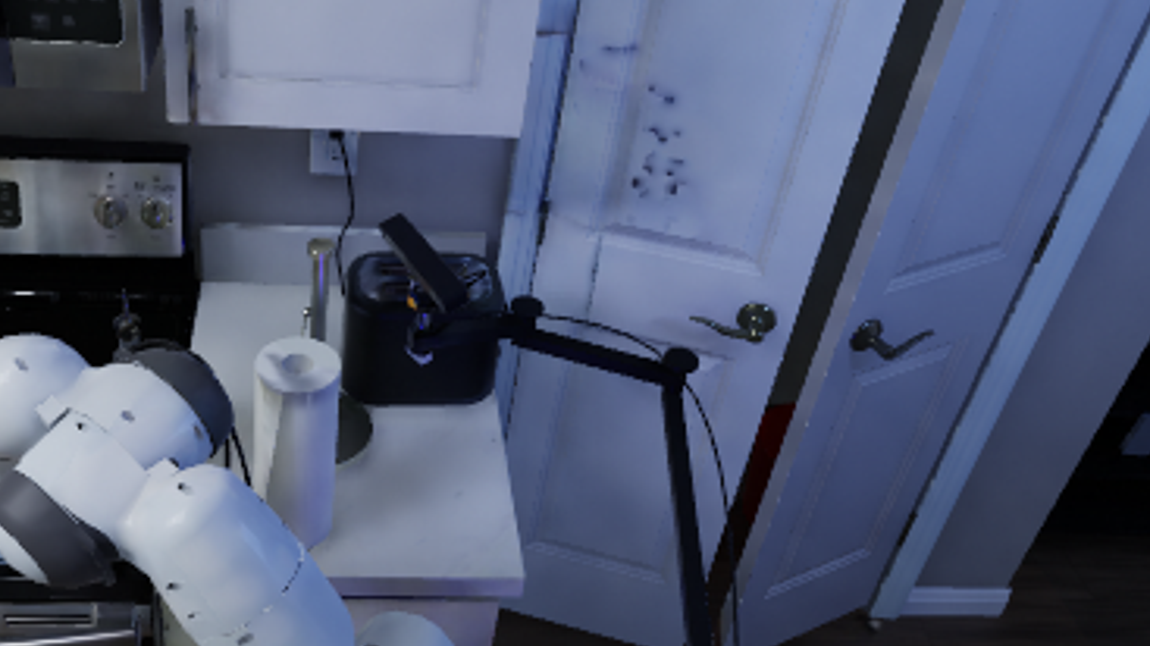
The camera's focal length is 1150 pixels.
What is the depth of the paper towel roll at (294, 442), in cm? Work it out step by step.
Physical span ~ 10.0 cm
Edge pixels: (254, 442), (335, 442)
Span in pixels = 335 - 254 = 81 px
Distance = focal length * physical span / span in pixels = 1150 * 10.0 / 81 = 142.0 cm
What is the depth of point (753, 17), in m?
1.684
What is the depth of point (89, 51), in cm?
131.8
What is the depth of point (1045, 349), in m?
2.208
